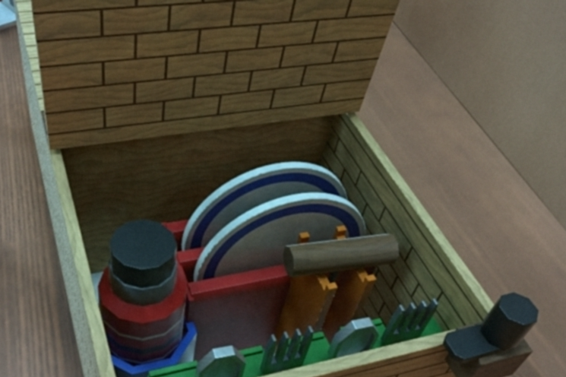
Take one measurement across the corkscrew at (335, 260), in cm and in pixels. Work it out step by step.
Physical size ≈ 6.2 cm
Edge pixels: (284, 267), (398, 253)
Size in pixels = √((398 − 284)² + (267 − 253)²) = 115 px
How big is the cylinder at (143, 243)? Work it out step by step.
Physical size ≈ 3.6 cm
Edge pixels: (143, 219), (143, 288)
Size in pixels = 288 − 219 = 69 px
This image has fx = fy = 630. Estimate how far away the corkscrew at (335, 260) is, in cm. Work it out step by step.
Distance from the camera = focal length × physical size ÷ size in pixels = 630 × 6.2 ÷ 115 = 34.0 cm
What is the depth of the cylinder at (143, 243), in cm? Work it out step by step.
Distance from the camera = focal length × physical size ÷ size in pixels = 630 × 3.6 ÷ 69 = 32.9 cm
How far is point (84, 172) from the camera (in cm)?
38.0
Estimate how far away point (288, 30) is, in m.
0.327
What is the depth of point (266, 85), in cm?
35.1
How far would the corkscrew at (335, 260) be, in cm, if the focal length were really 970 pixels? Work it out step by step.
Distance from the camera = focal length × physical size ÷ size in pixels = 970 × 6.2 ÷ 115 = 52.3 cm
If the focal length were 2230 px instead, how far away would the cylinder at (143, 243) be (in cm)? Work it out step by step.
Distance from the camera = focal length × physical size ÷ size in pixels = 2230 × 3.6 ÷ 69 = 116.3 cm
